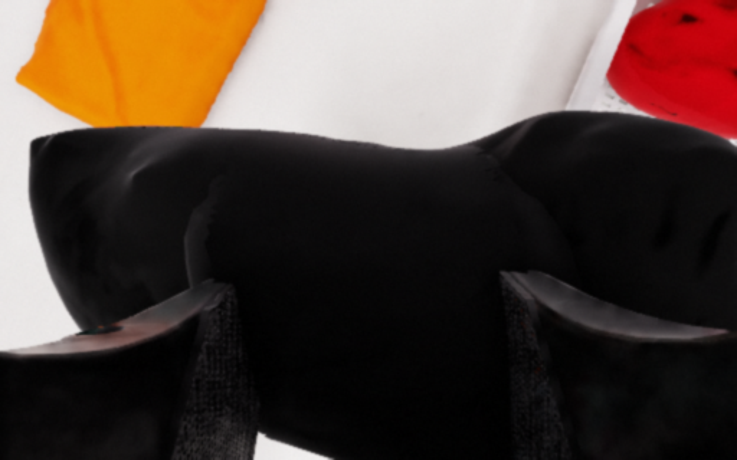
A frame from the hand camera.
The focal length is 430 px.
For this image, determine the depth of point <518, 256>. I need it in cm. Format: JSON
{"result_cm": 10.3}
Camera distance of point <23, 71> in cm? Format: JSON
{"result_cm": 37.7}
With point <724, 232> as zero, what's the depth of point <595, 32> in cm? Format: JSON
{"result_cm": 32.7}
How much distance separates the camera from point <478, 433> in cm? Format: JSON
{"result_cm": 10.8}
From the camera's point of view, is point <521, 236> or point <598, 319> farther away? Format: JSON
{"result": "point <521, 236>"}
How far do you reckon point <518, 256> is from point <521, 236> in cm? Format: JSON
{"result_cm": 0.7}
